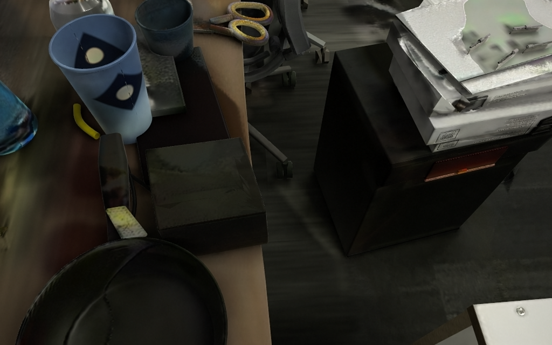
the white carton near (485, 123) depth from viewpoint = 75cm
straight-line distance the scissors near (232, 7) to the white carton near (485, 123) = 49cm
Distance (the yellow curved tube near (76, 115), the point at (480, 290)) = 117cm
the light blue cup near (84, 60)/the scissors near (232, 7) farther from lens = the scissors
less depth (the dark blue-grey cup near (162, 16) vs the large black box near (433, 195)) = the dark blue-grey cup
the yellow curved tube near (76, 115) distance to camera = 53cm
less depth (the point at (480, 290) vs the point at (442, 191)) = the point at (442, 191)
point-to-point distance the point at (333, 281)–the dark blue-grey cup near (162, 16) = 89cm
